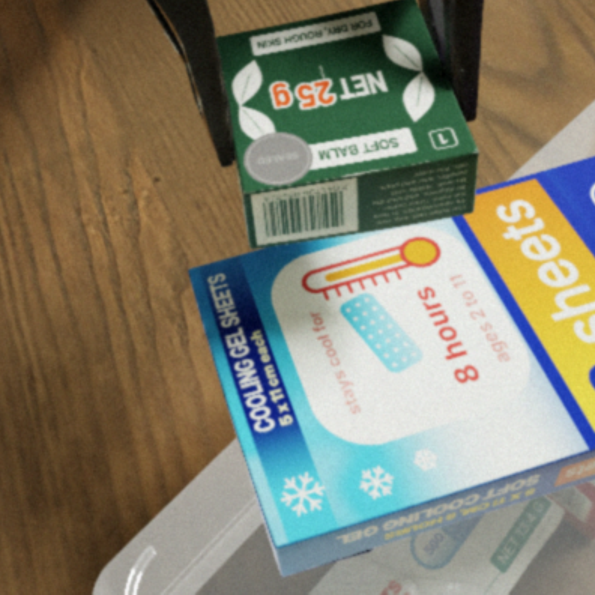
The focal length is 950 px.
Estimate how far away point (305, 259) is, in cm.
31.8
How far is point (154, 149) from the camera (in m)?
0.527
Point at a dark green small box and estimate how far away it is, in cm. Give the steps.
Position in the image: (350, 146)
Opposite edges: (232, 142), (457, 102)
Span in pixels = sqrt((457 - 232)^2 + (142 - 102)^2) = 229 px
Physical span: about 6.1 cm
Depth = focal length * physical span / span in pixels = 950 * 6.1 / 229 = 25.3 cm
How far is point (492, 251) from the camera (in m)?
0.308
